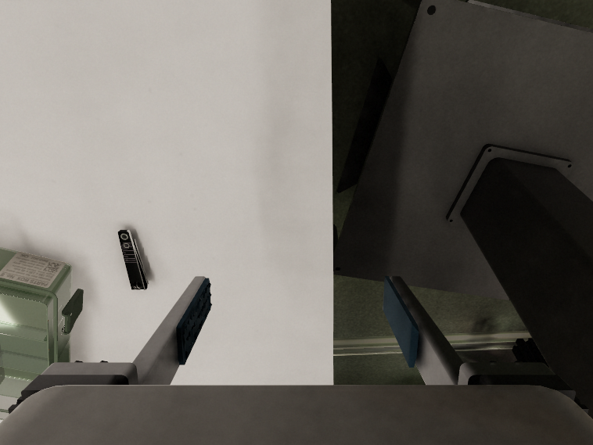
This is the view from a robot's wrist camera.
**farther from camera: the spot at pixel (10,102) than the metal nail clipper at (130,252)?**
No

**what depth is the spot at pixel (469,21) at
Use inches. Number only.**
22

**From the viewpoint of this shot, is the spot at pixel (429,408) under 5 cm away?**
No

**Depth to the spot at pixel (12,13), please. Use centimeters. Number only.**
20

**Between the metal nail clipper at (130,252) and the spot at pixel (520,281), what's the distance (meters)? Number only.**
0.54

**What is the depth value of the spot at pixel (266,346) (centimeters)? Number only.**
37

